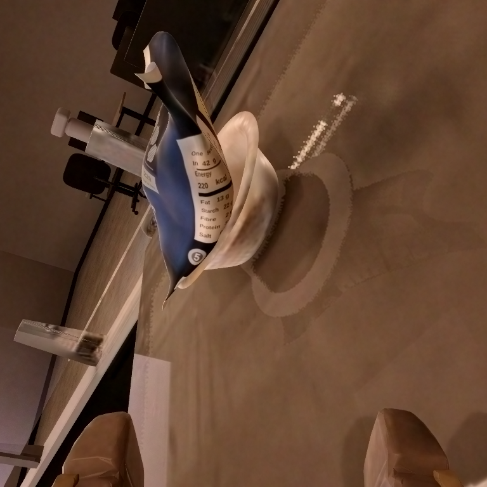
Distance from the fingertips to the blue chip bag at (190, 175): 17.8 cm.
Looking at the spot at (164, 227) and the spot at (200, 171), the one closer to the robot's fingers is the spot at (200, 171).
The TCP must translate sideways to align with the spot at (170, 269), by 5.5 cm left.
Along the tool axis, the spot at (170, 269) sits beyond the tool tip by 18.7 cm.
